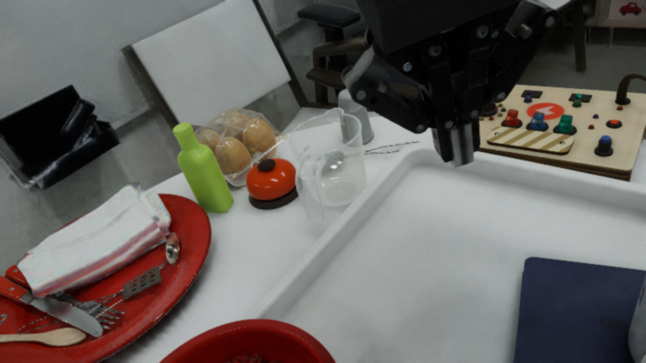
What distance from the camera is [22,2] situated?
103.0 cm

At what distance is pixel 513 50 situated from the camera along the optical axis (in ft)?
0.858

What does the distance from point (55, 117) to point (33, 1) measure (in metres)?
0.272

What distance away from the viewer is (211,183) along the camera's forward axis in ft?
1.744

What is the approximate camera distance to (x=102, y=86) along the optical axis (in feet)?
3.956

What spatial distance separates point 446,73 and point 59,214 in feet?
4.129

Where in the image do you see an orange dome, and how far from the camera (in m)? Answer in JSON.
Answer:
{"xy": [276, 174], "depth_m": 0.534}

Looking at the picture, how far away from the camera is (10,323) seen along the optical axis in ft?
1.535

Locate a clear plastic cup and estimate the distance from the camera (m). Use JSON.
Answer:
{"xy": [340, 165], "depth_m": 0.470}

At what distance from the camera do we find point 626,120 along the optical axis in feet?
1.554

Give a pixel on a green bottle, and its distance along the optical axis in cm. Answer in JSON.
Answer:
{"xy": [189, 162], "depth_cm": 51.7}

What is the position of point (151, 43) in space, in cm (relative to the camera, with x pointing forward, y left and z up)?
(122.8, 47.0, 38.0)

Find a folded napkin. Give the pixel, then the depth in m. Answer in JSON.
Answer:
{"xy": [140, 232], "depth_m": 0.520}

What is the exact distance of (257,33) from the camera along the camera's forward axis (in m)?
1.414

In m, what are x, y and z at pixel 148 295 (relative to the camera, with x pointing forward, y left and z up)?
(0.472, 0.184, -0.120)

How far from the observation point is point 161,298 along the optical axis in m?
0.442

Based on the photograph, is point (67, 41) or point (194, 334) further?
point (67, 41)

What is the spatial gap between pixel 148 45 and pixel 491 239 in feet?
3.635

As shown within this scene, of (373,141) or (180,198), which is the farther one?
(373,141)

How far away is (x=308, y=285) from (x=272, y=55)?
1.153m

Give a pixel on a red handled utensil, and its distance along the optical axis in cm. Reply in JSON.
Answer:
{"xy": [22, 297], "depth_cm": 48.1}
